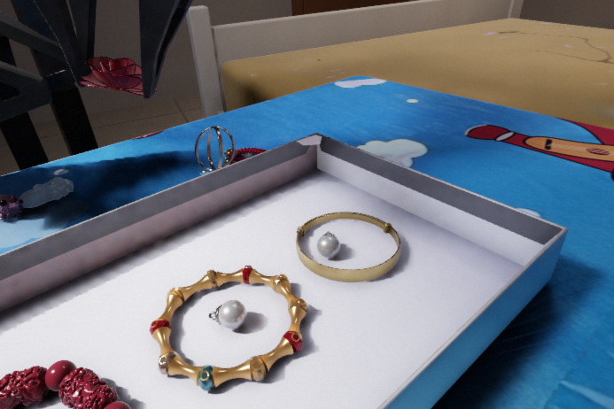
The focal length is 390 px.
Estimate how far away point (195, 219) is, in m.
0.263
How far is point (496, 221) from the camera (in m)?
0.212
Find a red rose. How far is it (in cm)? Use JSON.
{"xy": [126, 68], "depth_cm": 25.5}
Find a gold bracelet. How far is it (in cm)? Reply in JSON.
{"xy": [216, 374], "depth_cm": 15.8}
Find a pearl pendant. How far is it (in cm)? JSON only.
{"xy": [237, 314], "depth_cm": 18.0}
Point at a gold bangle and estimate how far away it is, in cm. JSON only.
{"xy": [369, 275], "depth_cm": 20.5}
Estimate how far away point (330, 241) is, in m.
0.219
